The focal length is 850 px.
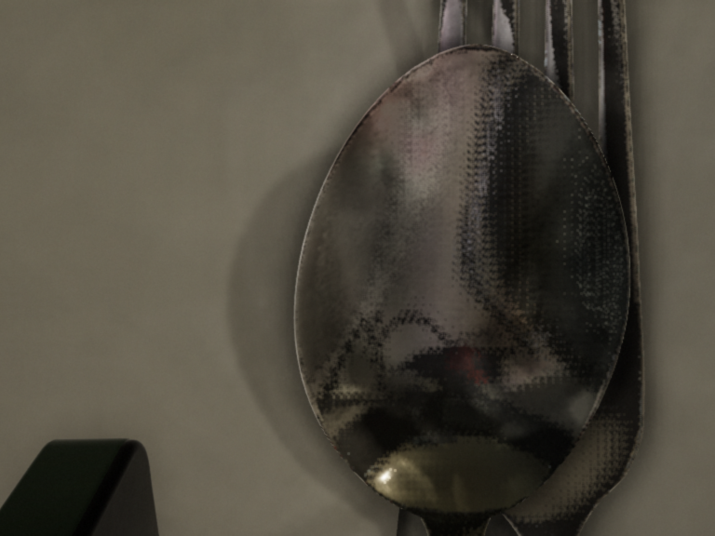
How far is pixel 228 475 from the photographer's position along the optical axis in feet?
0.362

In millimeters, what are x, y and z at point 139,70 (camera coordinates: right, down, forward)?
(-25, -23, 99)

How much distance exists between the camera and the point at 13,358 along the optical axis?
107 millimetres

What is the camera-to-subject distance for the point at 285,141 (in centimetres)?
10.0

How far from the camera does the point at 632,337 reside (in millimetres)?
105

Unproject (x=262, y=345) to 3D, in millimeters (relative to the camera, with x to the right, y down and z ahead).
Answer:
(-12, 10, 106)

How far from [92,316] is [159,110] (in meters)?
0.027

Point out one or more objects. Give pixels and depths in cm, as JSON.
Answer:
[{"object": "silver spoon", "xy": [441, 239], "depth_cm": 9.5}]

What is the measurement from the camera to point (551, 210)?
0.091m

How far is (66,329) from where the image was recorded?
0.350ft

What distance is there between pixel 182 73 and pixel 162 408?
42 mm

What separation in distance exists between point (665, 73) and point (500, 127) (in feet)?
0.094

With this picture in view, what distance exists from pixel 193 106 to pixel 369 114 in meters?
0.027

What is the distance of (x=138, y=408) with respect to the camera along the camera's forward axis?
10.8cm

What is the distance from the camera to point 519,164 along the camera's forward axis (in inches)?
3.48
